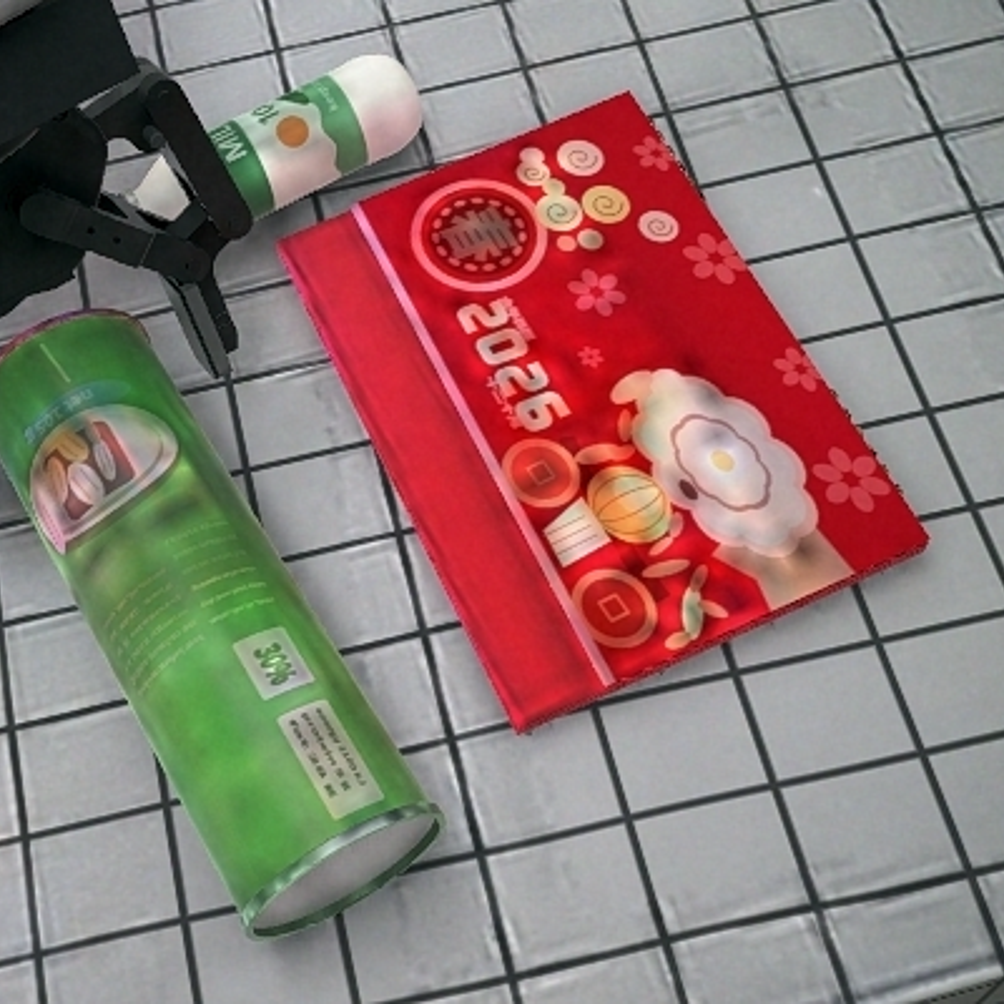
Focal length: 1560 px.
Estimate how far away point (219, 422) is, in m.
0.56
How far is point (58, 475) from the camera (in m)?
0.49
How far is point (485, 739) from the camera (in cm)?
50.0
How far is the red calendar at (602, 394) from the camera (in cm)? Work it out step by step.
True size ≈ 14.8 cm
Opposite edges: (399, 495), (775, 309)
Size in pixels = sqrt((775 - 399)^2 + (495 - 309)^2) = 419 px
Depth = focal length * true size / size in pixels = 1560 * 14.8 / 419 = 55.1 cm
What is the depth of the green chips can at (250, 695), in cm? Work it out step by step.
True size ≈ 20.8 cm
Opposite edges: (52, 318), (358, 900)
Size in pixels = sqrt((358 - 52)^2 + (900 - 318)^2) = 658 px
Depth = focal length * true size / size in pixels = 1560 * 20.8 / 658 = 49.3 cm
